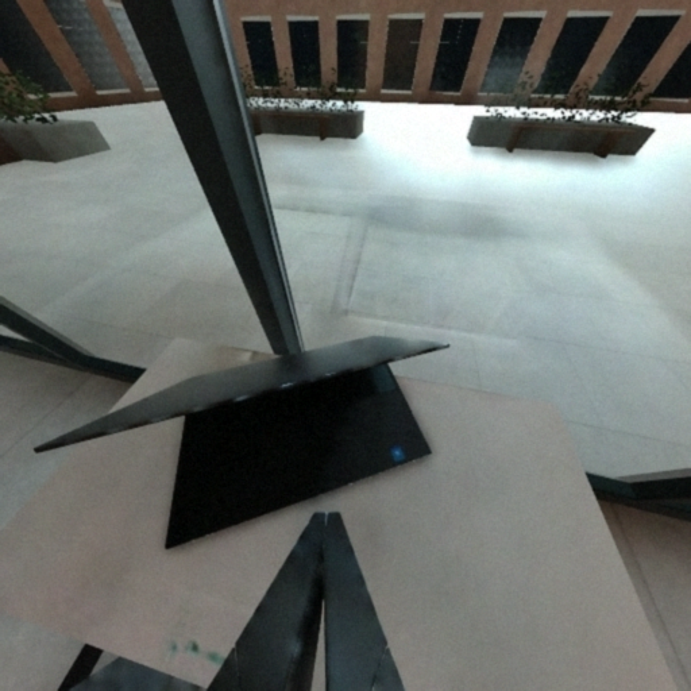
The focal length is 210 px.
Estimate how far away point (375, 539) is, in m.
0.282
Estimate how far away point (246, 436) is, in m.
0.343
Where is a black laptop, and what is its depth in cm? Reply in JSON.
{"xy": [296, 446], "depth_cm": 33.5}
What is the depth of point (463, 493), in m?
0.314
